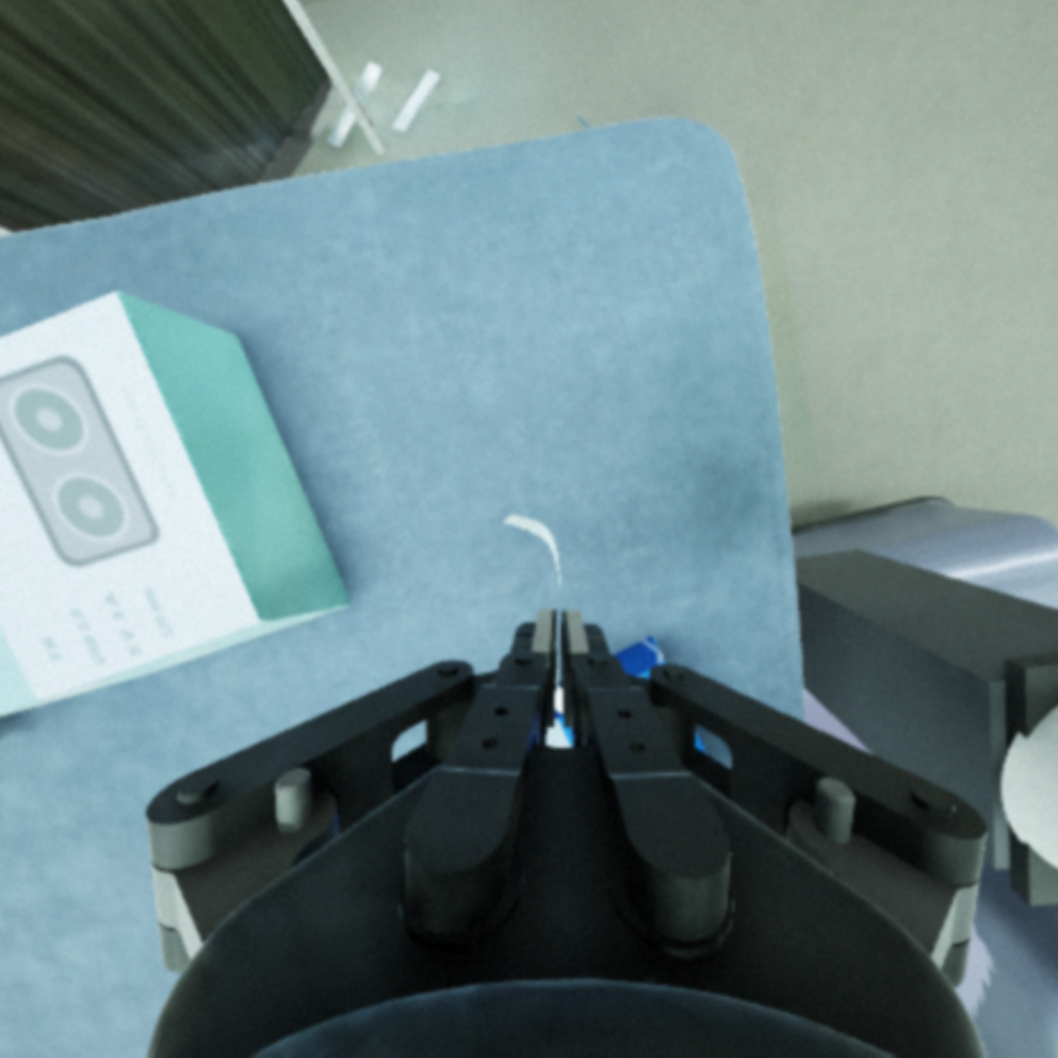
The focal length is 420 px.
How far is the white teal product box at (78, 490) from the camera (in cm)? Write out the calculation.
Physical size ≈ 17.3 cm
Edges: (15, 333), (151, 672)
Size in pixels = sqrt((151 - 15)^2 + (672 - 333)^2) = 365 px
Depth = focal length * physical size / size in pixels = 420 * 17.3 / 365 = 19.9 cm
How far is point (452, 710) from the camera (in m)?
0.098
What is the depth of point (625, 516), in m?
0.271
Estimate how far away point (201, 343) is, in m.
0.232
